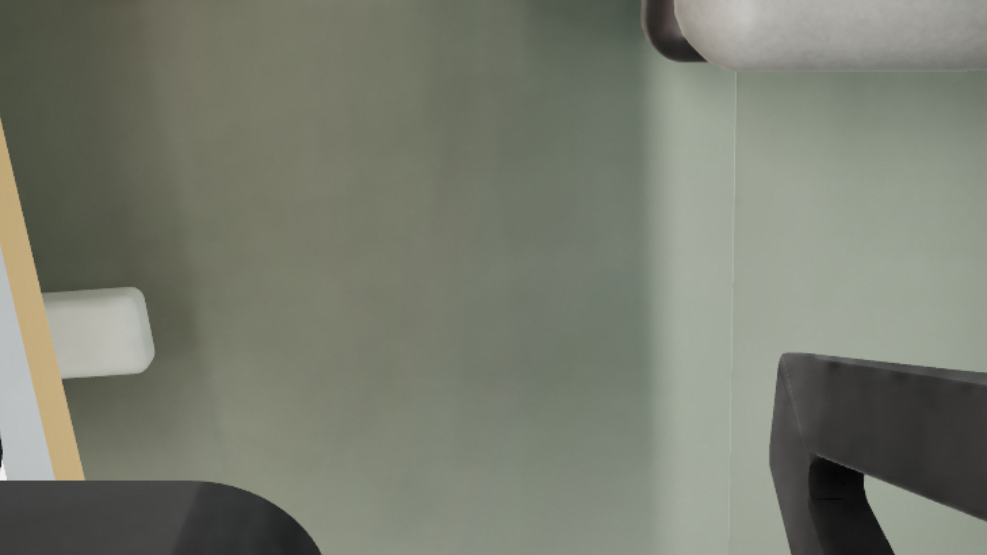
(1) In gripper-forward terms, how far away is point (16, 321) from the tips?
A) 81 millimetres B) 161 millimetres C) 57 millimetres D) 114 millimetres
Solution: D
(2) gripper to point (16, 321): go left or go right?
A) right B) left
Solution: B
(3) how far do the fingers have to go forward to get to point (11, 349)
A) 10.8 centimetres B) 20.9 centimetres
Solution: A
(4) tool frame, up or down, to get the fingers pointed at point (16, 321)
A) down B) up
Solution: A
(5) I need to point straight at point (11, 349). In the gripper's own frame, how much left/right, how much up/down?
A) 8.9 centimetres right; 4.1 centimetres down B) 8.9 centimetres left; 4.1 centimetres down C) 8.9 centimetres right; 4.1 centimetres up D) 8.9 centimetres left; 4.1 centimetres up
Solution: B
